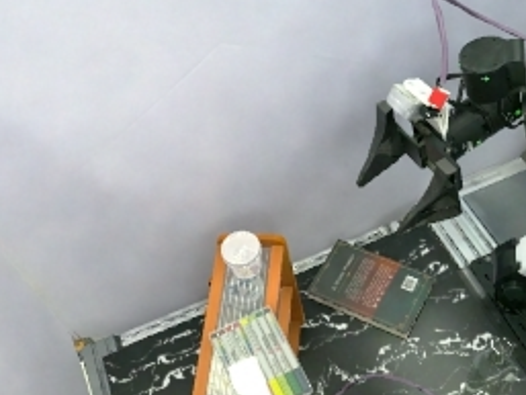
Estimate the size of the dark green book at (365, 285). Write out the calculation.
Actual span ≈ 20.9 cm
Edges: (321, 266), (421, 309)
Span in the image = sqrt((421 - 321)^2 + (309 - 266)^2) = 109 px
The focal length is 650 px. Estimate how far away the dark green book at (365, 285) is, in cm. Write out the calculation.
Distance = focal length * actual span / span in the image = 650 * 20.9 / 109 = 124.6 cm
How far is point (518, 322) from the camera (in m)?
1.157
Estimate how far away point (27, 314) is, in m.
1.069
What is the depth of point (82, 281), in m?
1.184
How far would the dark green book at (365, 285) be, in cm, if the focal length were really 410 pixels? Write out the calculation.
Distance = focal length * actual span / span in the image = 410 * 20.9 / 109 = 78.6 cm
